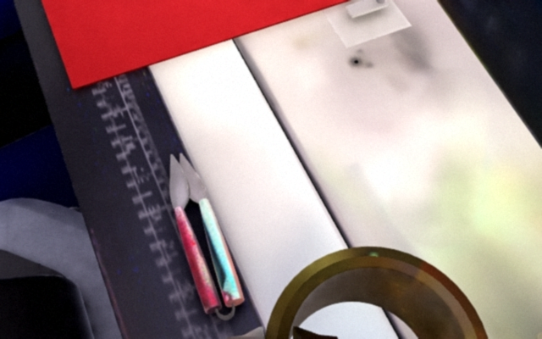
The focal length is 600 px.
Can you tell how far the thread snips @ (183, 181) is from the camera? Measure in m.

about 0.344 meters

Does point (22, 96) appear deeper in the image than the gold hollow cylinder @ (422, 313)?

yes

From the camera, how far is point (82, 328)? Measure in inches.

about 25.9 inches

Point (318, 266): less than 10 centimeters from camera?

no

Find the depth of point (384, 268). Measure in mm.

about 215 millimeters

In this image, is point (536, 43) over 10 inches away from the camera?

no

